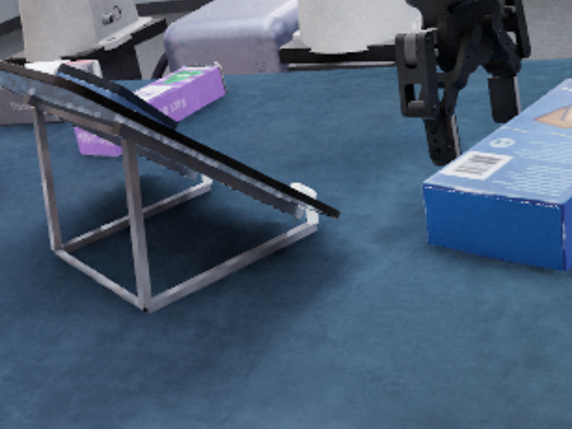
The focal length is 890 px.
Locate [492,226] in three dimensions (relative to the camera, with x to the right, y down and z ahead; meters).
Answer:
(0.129, 0.008, 0.563)

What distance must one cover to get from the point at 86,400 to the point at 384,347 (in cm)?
17.3

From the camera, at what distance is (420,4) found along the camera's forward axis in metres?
0.632

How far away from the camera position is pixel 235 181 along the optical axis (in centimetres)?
60.1

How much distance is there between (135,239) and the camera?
566mm

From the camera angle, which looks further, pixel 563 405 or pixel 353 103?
pixel 353 103

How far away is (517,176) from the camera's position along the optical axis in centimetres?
57.1

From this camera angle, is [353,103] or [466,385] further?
[353,103]

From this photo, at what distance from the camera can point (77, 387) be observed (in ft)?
1.694

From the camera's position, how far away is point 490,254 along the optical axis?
0.573 meters

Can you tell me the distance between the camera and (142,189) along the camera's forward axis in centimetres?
79.5

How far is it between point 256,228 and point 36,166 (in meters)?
0.333

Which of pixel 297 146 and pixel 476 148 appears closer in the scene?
pixel 476 148

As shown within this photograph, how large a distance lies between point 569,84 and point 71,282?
1.360ft

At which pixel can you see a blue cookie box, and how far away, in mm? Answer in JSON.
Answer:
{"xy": [528, 204], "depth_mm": 540}

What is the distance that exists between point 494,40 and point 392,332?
0.265m

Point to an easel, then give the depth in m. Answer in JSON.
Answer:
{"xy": [185, 161], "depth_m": 0.572}

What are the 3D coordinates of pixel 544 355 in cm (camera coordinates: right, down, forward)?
(13.6, 7.4, 47.4)

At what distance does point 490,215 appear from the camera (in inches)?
22.07
